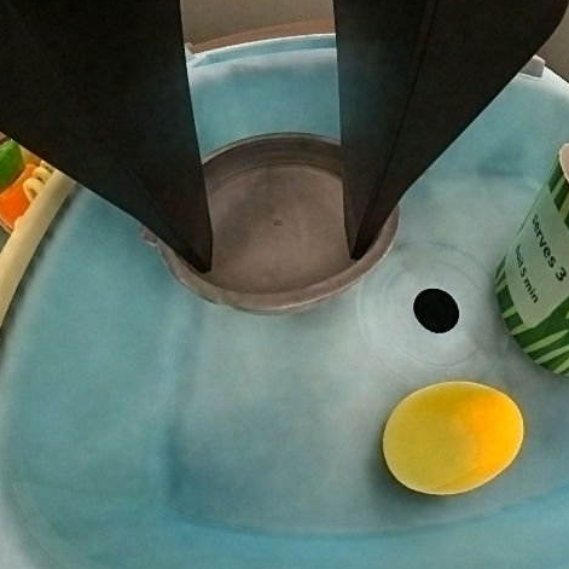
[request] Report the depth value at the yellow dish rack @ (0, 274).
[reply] Around 49 millimeters
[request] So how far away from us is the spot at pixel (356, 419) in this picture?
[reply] Around 81 millimeters
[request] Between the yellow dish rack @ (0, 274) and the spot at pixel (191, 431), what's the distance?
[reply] Around 71 millimeters
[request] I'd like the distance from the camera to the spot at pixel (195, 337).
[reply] Around 103 millimeters
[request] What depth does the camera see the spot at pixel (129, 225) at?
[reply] Around 88 millimeters
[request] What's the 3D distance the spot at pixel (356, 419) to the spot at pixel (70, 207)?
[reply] Around 104 millimeters
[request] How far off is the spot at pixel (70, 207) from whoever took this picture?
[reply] Around 70 millimeters
